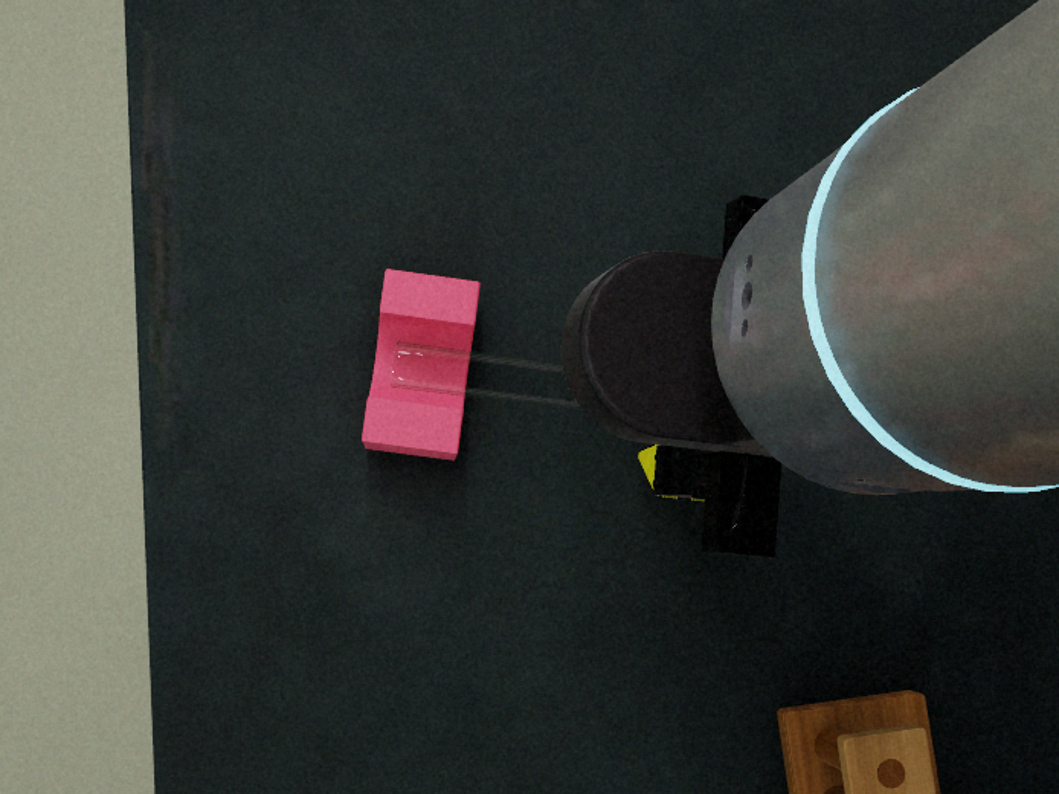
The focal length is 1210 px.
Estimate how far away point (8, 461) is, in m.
1.290
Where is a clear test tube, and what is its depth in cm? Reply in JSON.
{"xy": [505, 387], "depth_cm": 53.6}
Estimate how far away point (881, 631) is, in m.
0.570
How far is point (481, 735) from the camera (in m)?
0.555
